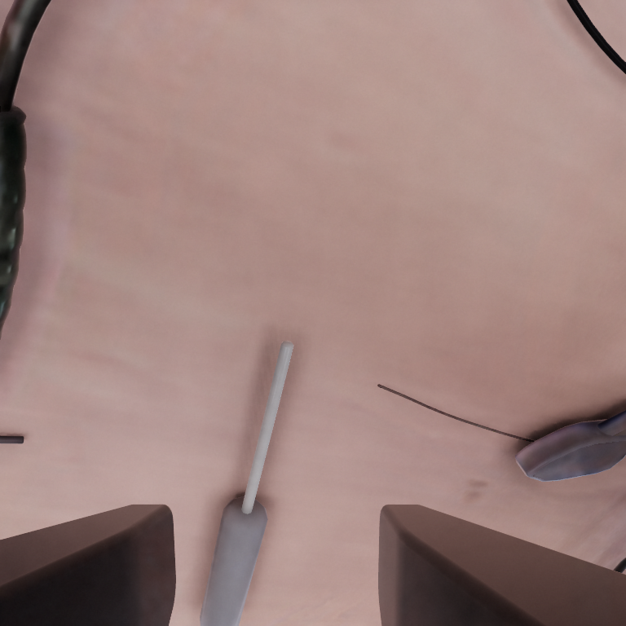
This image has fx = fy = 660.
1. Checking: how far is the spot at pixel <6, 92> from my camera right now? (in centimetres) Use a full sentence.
From where the picture was taken, the spot at pixel <6, 92> is about 14.7 cm away.
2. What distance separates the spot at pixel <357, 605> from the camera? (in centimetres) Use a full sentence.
The spot at pixel <357, 605> has a depth from the camera of 31.3 cm.
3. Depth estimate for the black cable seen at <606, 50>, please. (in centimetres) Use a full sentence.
The image puts the black cable seen at <606, 50> at a depth of 17.4 cm.
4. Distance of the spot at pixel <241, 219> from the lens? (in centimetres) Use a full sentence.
The spot at pixel <241, 219> has a depth from the camera of 18.8 cm.
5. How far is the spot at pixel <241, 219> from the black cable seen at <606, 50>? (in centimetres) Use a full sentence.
The spot at pixel <241, 219> and the black cable seen at <606, 50> are 10.8 cm apart.
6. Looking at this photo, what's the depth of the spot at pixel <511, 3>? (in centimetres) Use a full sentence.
The range from the camera to the spot at pixel <511, 3> is 17.0 cm.
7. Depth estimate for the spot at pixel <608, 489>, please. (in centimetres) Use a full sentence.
The range from the camera to the spot at pixel <608, 489> is 30.2 cm.
